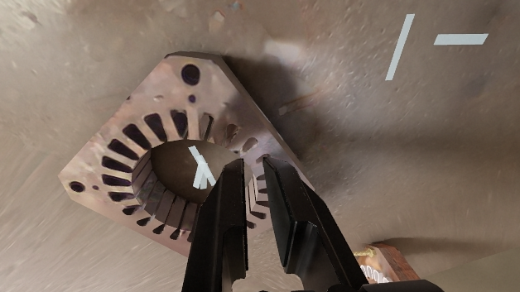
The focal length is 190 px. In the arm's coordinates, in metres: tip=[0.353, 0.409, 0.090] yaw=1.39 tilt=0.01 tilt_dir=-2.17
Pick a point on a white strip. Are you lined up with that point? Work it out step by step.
White strip: at (411, 16)
Where the gripper would land: (251, 151)
Error right in the picture ≈ 0.091 m
Error up in the picture ≈ 0.063 m
Picture right, in the arm's axes = (cos(yaw), sin(yaw)) = (cos(1.39), sin(1.39)) = (0.180, 0.984)
Picture up, in the arm's axes = (-sin(yaw), cos(yaw)) = (-0.984, 0.180)
Move = error right * picture right + error up * picture up = 0.091 * (0.180, 0.984) + 0.063 * (-0.984, 0.180) = (-0.046, 0.101) m
New position = tip + move = (0.353, 0.409) + (-0.046, 0.101) = (0.307, 0.510) m
Distance to move = sqrt((-0.046)^2 + 0.101^2) = 0.111 m
Lined up (within 0.02 m)? 0.111 >= 0.02, so no
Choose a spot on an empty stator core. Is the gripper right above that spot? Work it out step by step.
Empty stator core: at (126, 183)
Where the gripper would land: (251, 151)
Error right in the picture ≈ -0.081 m
Error up in the picture ≈ -0.022 m
Picture right, in the arm's axes = (cos(yaw), sin(yaw)) = (cos(1.39), sin(1.39)) = (0.180, 0.984)
Picture up, in the arm's axes = (-sin(yaw), cos(yaw)) = (-0.984, 0.180)
Move = error right * picture right + error up * picture up = -0.081 * (0.180, 0.984) + (-0.022) * (-0.984, 0.180) = (0.007, -0.084) m
New position = tip + move = (0.353, 0.409) + (0.007, -0.084) = (0.360, 0.325) m
Distance to move = sqrt(0.007^2 + (-0.084)^2) = 0.084 m
Lined up (within 0.02 m)? 0.084 >= 0.02, so no
